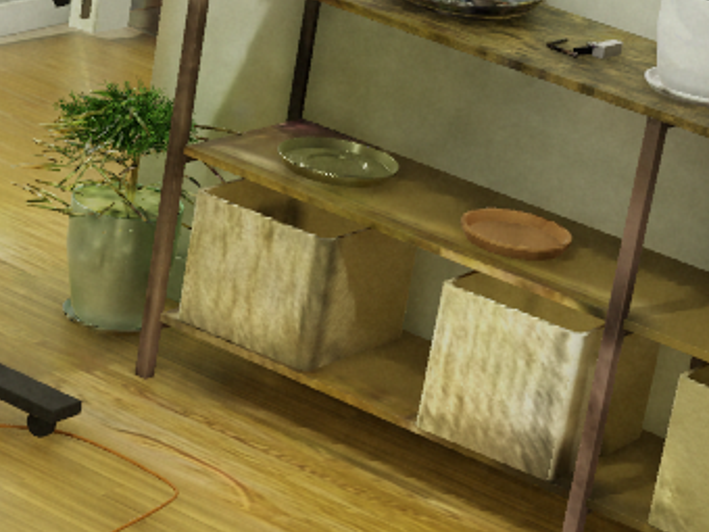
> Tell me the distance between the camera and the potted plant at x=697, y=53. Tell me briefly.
Around 404 centimetres.
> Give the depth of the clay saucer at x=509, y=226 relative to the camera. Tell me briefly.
Maybe 445 centimetres.
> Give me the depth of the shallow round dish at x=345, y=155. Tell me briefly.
Roughly 465 centimetres from the viewpoint.
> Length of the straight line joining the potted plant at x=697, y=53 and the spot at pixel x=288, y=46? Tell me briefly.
Just about 101 centimetres.
